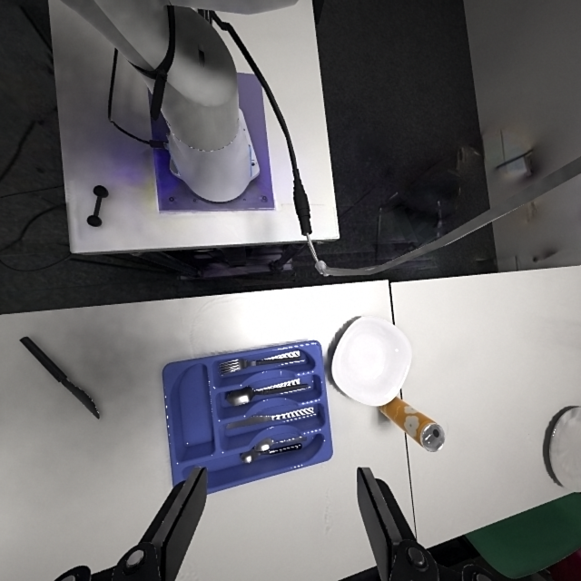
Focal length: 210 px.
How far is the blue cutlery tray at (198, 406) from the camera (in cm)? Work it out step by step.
True size ≈ 34.7 cm
Opposite edges: (167, 431), (328, 406)
Apparent size = √((328 - 167)² + (431 - 406)²) = 163 px
Distance from the camera = focal length × true size / apparent size = 210 × 34.7 / 163 = 44.7 cm
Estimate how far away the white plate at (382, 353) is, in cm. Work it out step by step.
True size ≈ 21.3 cm
Opposite edges: (353, 398), (391, 323)
Apparent size = √((391 - 353)² + (398 - 323)²) = 84 px
Distance from the camera = focal length × true size / apparent size = 210 × 21.3 / 84 = 53.2 cm
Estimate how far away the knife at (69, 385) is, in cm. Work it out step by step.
True size ≈ 20.9 cm
Opposite edges: (21, 338), (98, 413)
Apparent size = √((98 - 21)² + (413 - 338)²) = 107 px
Distance from the camera = focal length × true size / apparent size = 210 × 20.9 / 107 = 41.0 cm
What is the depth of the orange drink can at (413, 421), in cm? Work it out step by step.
True size ≈ 5.4 cm
Opposite edges: (405, 431), (421, 413)
Apparent size = √((421 - 405)² + (431 - 413)²) = 24 px
Distance from the camera = focal length × true size / apparent size = 210 × 5.4 / 24 = 47.2 cm
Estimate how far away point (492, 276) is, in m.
0.65
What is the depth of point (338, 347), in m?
0.50
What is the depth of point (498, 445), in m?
0.63
